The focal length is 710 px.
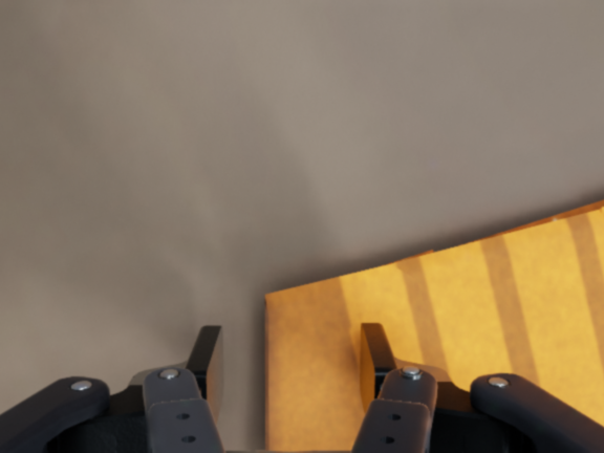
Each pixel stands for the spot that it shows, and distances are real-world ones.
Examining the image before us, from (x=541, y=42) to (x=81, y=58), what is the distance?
0.135m

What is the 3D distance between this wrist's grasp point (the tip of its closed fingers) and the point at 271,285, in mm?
23

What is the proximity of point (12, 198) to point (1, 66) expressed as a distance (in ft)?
0.127

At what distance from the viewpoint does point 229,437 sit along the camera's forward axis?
22.7cm

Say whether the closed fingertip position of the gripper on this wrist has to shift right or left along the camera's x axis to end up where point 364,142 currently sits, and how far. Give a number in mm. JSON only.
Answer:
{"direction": "right", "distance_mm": 22}

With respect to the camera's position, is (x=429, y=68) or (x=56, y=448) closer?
(x=56, y=448)

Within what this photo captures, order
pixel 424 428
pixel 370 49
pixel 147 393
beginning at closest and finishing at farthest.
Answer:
pixel 424 428
pixel 147 393
pixel 370 49

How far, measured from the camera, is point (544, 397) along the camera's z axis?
14.7 centimetres

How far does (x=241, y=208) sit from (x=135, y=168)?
0.111 feet

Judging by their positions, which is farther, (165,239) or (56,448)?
(165,239)

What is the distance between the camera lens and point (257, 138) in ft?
0.691

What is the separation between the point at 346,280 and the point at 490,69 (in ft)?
0.248

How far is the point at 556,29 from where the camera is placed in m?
0.207

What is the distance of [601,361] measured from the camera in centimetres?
21.3

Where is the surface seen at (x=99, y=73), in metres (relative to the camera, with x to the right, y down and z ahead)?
(-0.059, -0.045, 0.206)

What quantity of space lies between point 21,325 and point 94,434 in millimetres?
82

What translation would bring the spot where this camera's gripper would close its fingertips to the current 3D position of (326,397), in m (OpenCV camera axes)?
(0.011, 0.014, 0.006)

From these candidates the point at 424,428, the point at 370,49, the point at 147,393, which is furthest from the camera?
the point at 370,49

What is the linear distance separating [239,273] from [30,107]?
0.259 feet

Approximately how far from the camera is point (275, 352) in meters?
0.213

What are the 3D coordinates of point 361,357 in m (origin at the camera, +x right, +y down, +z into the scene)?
(0.017, 0.038, 0.203)

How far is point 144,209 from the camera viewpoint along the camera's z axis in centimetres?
21.3

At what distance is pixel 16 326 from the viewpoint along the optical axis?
21.9 cm

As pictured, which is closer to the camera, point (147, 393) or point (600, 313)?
point (147, 393)

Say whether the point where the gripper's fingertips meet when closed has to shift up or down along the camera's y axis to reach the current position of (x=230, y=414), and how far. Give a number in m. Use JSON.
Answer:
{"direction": "down", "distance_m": 0.022}

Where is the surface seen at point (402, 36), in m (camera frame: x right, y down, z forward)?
(0.029, -0.056, 0.206)

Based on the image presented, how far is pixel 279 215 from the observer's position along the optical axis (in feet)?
0.705
